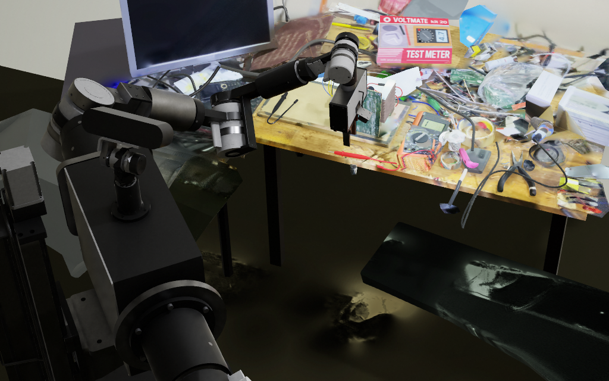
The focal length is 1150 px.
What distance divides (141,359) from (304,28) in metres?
1.500

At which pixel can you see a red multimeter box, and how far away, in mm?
(396, 42), 3081 mm

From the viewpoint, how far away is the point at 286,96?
3.028 meters

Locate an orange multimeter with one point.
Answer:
(421,143)

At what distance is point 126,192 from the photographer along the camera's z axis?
2.034m

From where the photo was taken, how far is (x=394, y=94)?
9.526 feet

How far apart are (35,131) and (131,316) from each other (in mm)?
1377

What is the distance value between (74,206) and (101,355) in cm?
29.0

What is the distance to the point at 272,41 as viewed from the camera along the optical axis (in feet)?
10.739

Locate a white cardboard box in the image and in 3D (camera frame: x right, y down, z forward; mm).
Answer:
[547,79], at (618, -282, 2936)

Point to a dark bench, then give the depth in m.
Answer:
[508,318], 2.816 m

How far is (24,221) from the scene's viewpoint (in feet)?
6.461

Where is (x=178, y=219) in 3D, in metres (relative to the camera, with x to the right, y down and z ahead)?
(-0.225, 0.053, 2.066)

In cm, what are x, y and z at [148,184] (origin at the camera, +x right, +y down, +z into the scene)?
(-28.8, -1.2, 213.9)

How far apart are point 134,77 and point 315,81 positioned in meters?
0.513

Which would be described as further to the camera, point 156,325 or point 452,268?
point 452,268

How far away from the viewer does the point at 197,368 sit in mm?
1902

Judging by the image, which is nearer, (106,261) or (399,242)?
(106,261)

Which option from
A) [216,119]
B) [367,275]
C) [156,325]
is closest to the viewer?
[156,325]

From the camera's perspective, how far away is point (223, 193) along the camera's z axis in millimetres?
2943

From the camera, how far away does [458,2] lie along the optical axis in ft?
10.401
